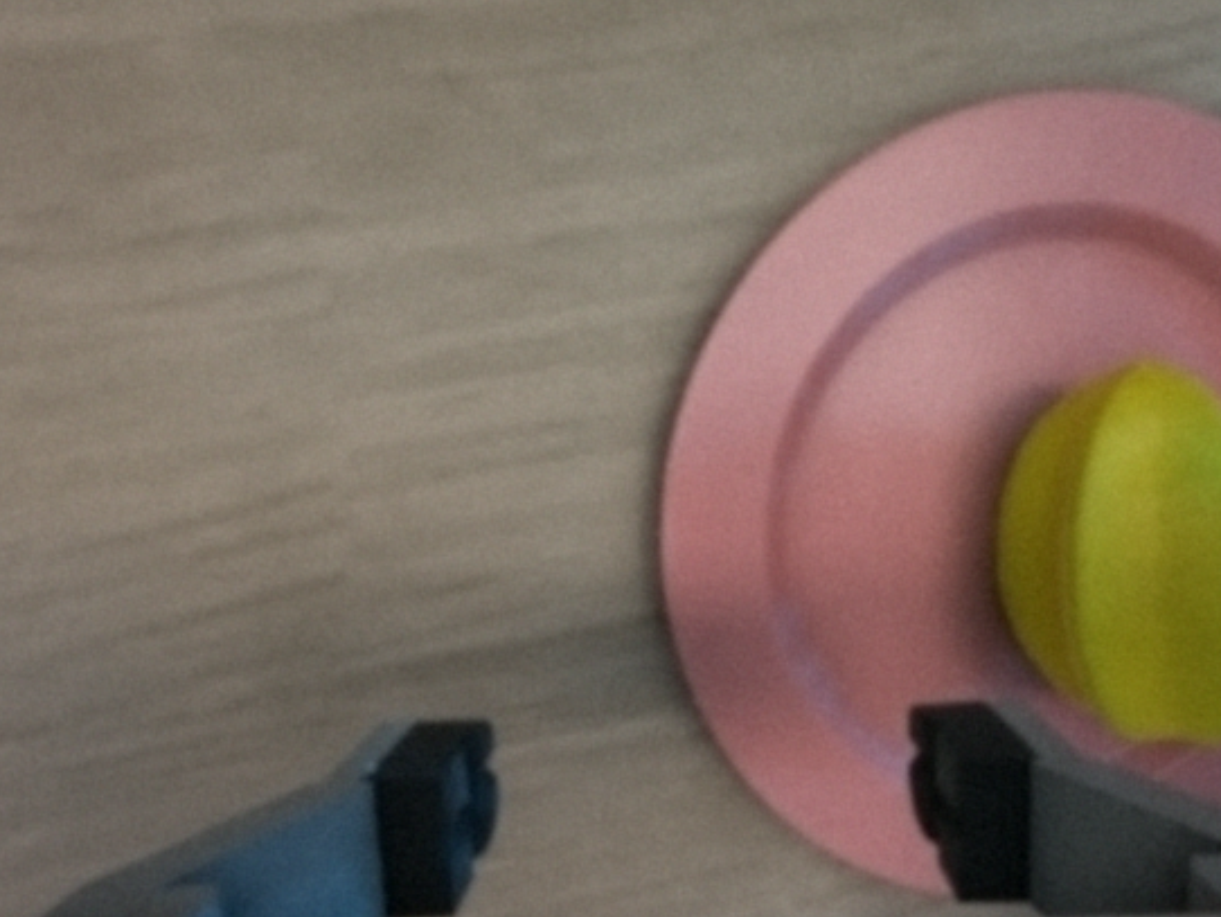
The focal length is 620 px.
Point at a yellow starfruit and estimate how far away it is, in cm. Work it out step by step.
Location: (1116, 490)
Edges: (1108, 371), (1151, 738)
Apparent size = sqrt((1151 - 1108)^2 + (738 - 371)^2) = 370 px
True size ≈ 9.4 cm
Depth = focal length * true size / apparent size = 620 * 9.4 / 370 = 15.8 cm
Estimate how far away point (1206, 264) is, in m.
0.19
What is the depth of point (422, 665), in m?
0.18
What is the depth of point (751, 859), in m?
0.20
